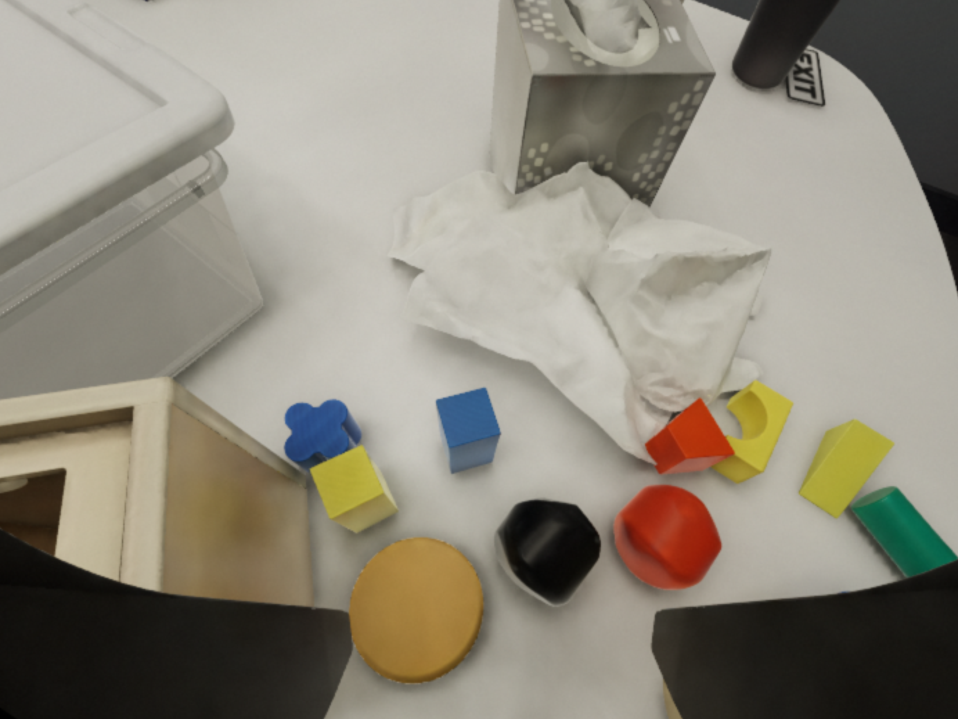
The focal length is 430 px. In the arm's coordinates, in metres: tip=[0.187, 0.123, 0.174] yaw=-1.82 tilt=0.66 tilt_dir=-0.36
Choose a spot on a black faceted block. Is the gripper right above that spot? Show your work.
Black faceted block: at (546, 557)
Going straight down, the gripper lands at: (477, 603)
Offset right in the picture ≈ 0.033 m
Offset up in the picture ≈ 0.023 m
Picture right, in the arm's axes = (cos(yaw), sin(yaw)) = (cos(-1.82), sin(-1.82)) = (-0.247, -0.969)
Picture up, in the arm's axes = (-sin(yaw), cos(yaw)) = (0.969, -0.247)
Move = offset right × picture right + offset up × picture up = 0.033 × (-0.247, -0.969) + 0.023 × (0.969, -0.247) = (0.014, -0.038) m
Goal = tip + move = (0.187, 0.123) + (0.014, -0.038) = (0.201, 0.085) m
Distance to move = √(0.014² + (-0.038)²) = 0.040 m
Lined up (within 0.02 m)? 0.040 ≥ 0.02, so no
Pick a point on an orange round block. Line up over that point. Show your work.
Orange round block: at (434, 615)
Going straight down, the gripper lands at: (477, 603)
Offset right in the picture ≈ -0.023 m
Offset up in the picture ≈ -0.006 m
Picture right, in the arm's axes = (cos(yaw), sin(yaw)) = (cos(-1.82), sin(-1.82)) = (-0.247, -0.969)
Picture up, in the arm's axes = (-sin(yaw), cos(yaw)) = (0.969, -0.247)
Move = offset right × picture right + offset up × picture up = -0.023 × (-0.247, -0.969) + (-0.006) × (0.969, -0.247) = (0.000, 0.024) m
Goal = tip + move = (0.187, 0.123) + (0.000, 0.024) = (0.187, 0.147) m
Distance to move = √(0.000² + 0.024²) = 0.024 m
Lined up before moving (within 0.02 m)? 0.024 ≥ 0.02, so no
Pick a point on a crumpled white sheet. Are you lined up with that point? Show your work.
Crumpled white sheet: at (665, 299)
Going straight down, the gripper lands at: (477, 603)
Offset right in the picture ≈ 0.117 m
Offset up in the picture ≈ 0.182 m
Picture right, in the arm's axes = (cos(yaw), sin(yaw)) = (cos(-1.82), sin(-1.82)) = (-0.247, -0.969)
Picture up, in the arm's axes = (-sin(yaw), cos(yaw)) = (0.969, -0.247)
Move = offset right × picture right + offset up × picture up = 0.117 × (-0.247, -0.969) + 0.182 × (0.969, -0.247) = (0.147, -0.158) m
Goal = tip + move = (0.187, 0.123) + (0.147, -0.158) = (0.334, -0.035) m
Distance to move = √(0.147² + (-0.158)²) = 0.216 m
Lined up (within 0.02 m)? 0.216 ≥ 0.02, so no
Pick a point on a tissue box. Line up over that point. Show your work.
Tissue box: at (631, 122)
Going straight down, the gripper lands at: (477, 603)
Offset right in the picture ≈ 0.091 m
Offset up in the picture ≈ 0.287 m
Picture right, in the arm's axes = (cos(yaw), sin(yaw)) = (cos(-1.82), sin(-1.82)) = (-0.247, -0.969)
Picture up, in the arm's axes = (-sin(yaw), cos(yaw)) = (0.969, -0.247)
Move = offset right × picture right + offset up × picture up = 0.091 × (-0.247, -0.969) + 0.287 × (0.969, -0.247) = (0.256, -0.159) m
Goal = tip + move = (0.187, 0.123) + (0.256, -0.159) = (0.443, -0.036) m
Distance to move = √(0.256² + (-0.159)²) = 0.301 m
Lined up before moving (within 0.02 m)? 0.301 ≥ 0.02, so no
